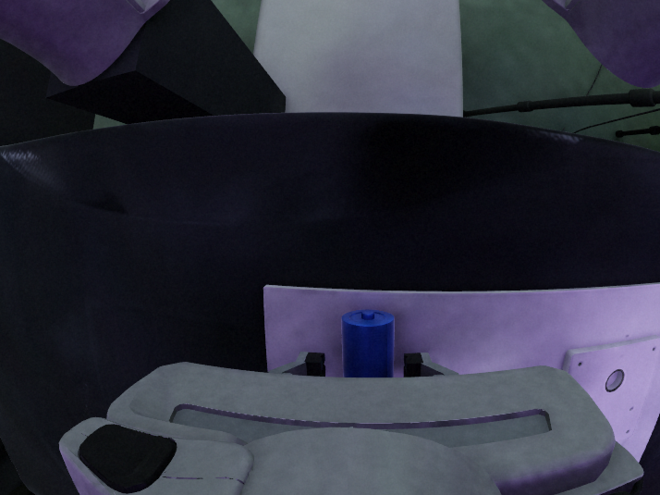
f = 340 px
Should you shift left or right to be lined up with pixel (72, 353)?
Left.
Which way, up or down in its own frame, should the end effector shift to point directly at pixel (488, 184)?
Up.
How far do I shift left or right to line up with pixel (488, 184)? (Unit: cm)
8.4 centimetres to the right.
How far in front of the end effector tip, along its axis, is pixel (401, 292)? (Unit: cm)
2.2 centimetres.
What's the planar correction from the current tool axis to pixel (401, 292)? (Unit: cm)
2.4 centimetres to the right and 3.9 centimetres up.
